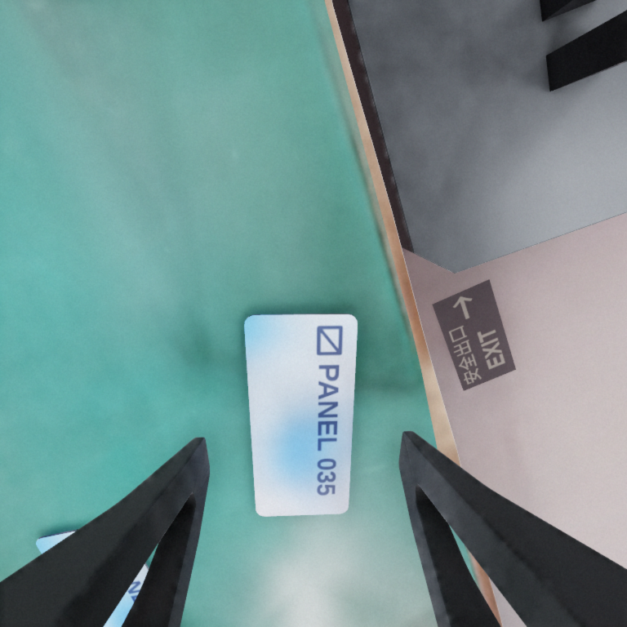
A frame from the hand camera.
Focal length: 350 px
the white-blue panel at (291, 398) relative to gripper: Left by 0.4 cm, up by 0.6 cm, forward by 1.7 cm
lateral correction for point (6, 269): Left
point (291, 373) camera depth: 11.5 cm
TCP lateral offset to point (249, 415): Left by 1.9 cm
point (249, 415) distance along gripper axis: 1.9 cm
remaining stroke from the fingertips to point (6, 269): 2.3 cm
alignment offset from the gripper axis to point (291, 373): Left by 0.4 cm, up by 1.6 cm
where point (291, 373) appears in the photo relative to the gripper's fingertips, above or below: Above
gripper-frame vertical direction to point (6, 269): Up
